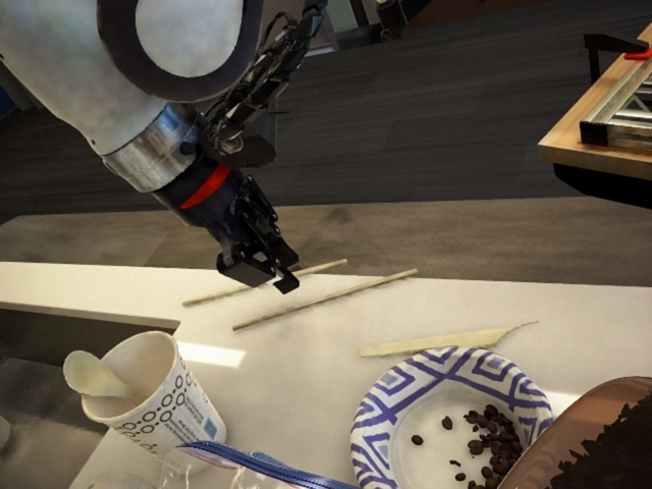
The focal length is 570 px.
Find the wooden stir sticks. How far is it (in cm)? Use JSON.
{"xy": [406, 275], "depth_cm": 60.0}
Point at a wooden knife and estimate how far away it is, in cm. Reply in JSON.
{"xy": [478, 335], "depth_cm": 51.0}
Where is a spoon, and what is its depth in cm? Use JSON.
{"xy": [76, 363], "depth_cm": 47.8}
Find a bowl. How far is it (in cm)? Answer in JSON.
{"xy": [414, 384], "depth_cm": 47.4}
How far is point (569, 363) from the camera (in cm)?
46.2
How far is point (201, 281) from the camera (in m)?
0.733
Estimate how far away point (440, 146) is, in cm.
234.0
